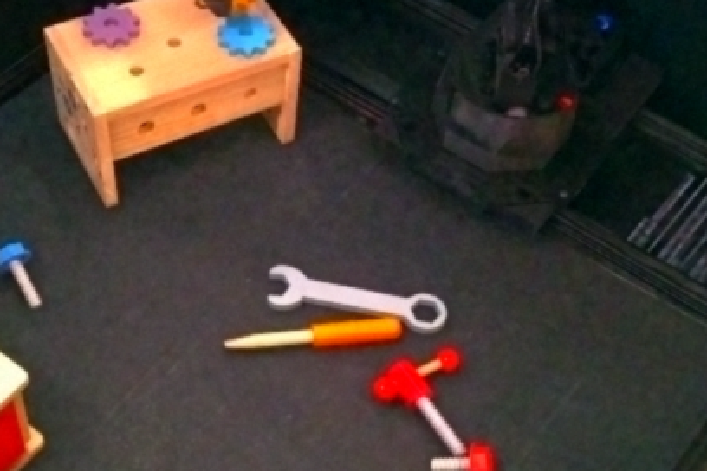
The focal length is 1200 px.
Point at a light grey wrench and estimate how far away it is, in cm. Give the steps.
Pixel: (305, 290)
Edge pixels: (289, 289), (446, 314)
Apparent size = sqrt((446 - 289)^2 + (314 - 289)^2) = 159 px
Real size ≈ 14.2 cm
Distance from the camera = focal length * real size / apparent size = 1200 * 14.2 / 159 = 107.2 cm
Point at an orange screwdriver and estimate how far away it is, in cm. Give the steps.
Pixel: (343, 335)
Edge pixels: (223, 343), (401, 327)
Apparent size = sqrt((401 - 223)^2 + (343 - 327)^2) = 179 px
Real size ≈ 15.6 cm
Distance from the camera = focal length * real size / apparent size = 1200 * 15.6 / 179 = 104.6 cm
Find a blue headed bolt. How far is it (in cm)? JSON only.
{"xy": [18, 255], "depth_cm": 106.8}
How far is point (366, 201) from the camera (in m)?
1.160
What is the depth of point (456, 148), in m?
1.145
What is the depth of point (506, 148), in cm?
111.2
